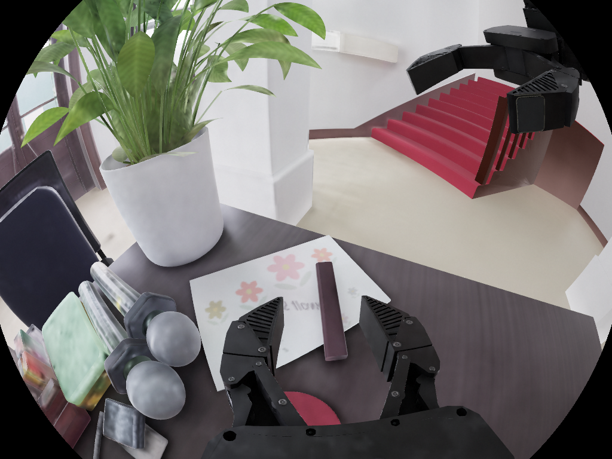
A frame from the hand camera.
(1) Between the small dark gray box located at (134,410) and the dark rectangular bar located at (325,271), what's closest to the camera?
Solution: the small dark gray box
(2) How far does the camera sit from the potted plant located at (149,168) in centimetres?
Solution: about 17.7 cm
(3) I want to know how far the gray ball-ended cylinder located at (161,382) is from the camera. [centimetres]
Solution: about 11.8 cm
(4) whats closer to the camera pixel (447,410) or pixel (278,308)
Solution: pixel (447,410)
